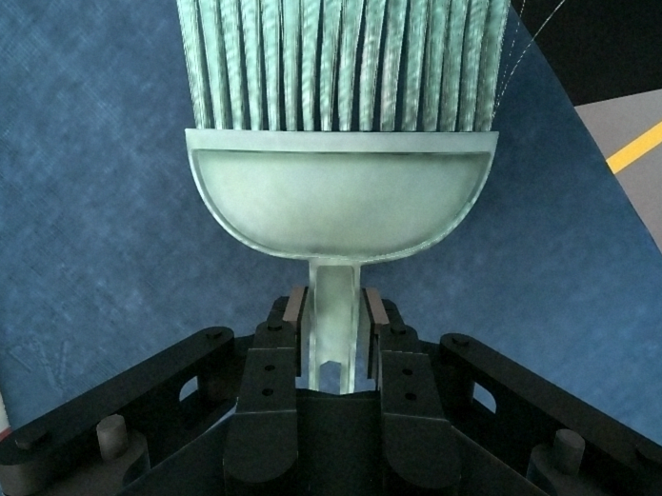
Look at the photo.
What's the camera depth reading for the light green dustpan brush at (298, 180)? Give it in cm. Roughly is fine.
15 cm.
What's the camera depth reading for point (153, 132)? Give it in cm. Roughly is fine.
21 cm.
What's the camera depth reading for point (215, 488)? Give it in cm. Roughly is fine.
6 cm.
